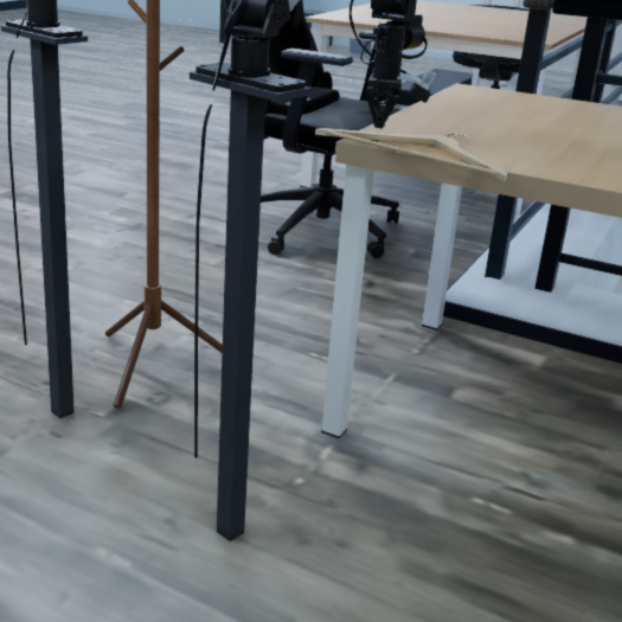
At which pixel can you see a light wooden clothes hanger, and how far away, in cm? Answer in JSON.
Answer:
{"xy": [501, 175], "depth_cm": 171.9}

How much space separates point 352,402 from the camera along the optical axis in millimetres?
2394

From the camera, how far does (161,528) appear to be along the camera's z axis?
6.123ft

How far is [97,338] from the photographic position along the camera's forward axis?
8.534ft

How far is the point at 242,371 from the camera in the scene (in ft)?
5.533

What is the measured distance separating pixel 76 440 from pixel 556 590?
1.122 m

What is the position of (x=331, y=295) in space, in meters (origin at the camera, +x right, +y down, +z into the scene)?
(0.058, -0.054, 3.001)

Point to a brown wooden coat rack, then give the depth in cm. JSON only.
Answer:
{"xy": [152, 293], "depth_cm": 235.7}

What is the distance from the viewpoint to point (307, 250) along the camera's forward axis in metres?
3.354

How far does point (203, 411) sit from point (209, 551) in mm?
530

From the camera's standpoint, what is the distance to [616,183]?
175.7 cm

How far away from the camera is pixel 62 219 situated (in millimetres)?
1998

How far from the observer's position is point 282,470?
209.0 centimetres

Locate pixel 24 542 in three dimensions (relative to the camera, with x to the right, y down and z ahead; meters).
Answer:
(-0.594, 0.475, 1.789)
